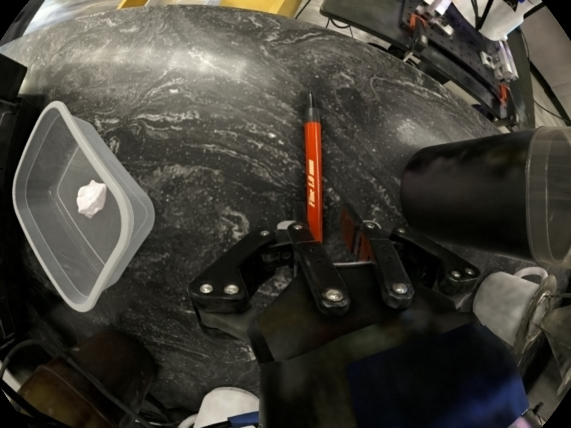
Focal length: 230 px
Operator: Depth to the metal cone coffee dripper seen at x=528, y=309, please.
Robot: Roughly 12.2 cm
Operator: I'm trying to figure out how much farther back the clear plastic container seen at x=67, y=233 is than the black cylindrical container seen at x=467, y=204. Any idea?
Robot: Roughly 6.8 cm
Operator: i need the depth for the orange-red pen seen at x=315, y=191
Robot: Roughly 18.5 cm
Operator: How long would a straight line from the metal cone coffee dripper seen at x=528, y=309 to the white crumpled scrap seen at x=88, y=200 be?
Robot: Roughly 45.8 cm
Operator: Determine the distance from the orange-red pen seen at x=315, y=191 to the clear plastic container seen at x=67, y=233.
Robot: Roughly 28.3 cm
